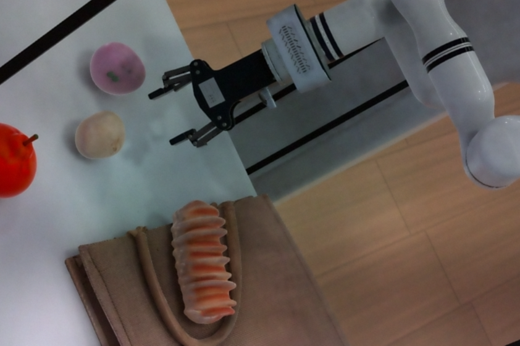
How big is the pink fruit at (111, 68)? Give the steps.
Real size ≈ 6.7 cm
Edges: (90, 68), (145, 68)
Apparent size = 145 - 90 = 55 px
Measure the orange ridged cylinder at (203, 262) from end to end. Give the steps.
Real size ≈ 14.6 cm
Edges: (193, 200), (213, 322)
Apparent size = sqrt((213 - 193)^2 + (322 - 200)^2) = 124 px
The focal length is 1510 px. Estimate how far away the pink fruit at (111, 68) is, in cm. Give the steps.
Distance from the camera = focal length * real size / apparent size = 1510 * 6.7 / 55 = 183.9 cm
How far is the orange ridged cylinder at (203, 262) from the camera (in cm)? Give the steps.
Distance from the camera = focal length * real size / apparent size = 1510 * 14.6 / 124 = 177.8 cm
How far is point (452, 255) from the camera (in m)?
3.630
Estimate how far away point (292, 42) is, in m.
1.669
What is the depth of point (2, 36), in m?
1.778
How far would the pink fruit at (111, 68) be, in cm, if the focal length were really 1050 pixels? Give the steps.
Distance from the camera = focal length * real size / apparent size = 1050 * 6.7 / 55 = 127.9 cm
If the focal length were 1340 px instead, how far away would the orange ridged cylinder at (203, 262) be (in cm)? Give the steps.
Distance from the camera = focal length * real size / apparent size = 1340 * 14.6 / 124 = 157.8 cm
